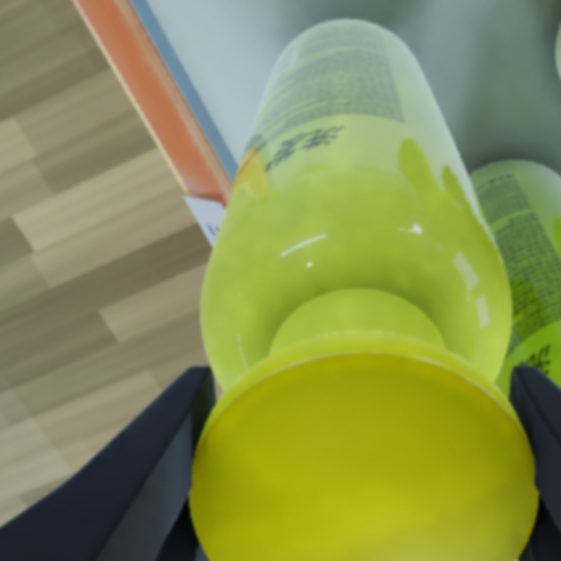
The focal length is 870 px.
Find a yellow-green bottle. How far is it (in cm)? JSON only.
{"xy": [393, 205], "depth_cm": 12.5}
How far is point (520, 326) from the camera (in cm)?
21.3
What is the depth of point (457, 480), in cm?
9.7
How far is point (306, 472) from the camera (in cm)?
9.6
